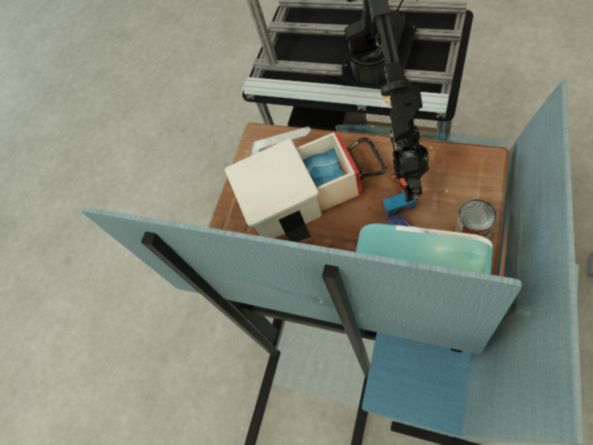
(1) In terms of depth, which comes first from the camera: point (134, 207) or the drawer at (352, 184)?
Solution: the drawer at (352, 184)
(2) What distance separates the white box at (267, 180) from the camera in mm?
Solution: 978 mm
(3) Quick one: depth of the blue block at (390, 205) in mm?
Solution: 981 mm
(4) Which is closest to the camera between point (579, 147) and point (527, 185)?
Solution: point (527, 185)
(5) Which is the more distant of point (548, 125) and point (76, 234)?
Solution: point (76, 234)
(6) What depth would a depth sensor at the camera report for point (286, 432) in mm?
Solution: 1489 mm
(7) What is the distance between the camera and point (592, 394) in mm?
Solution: 1375 mm
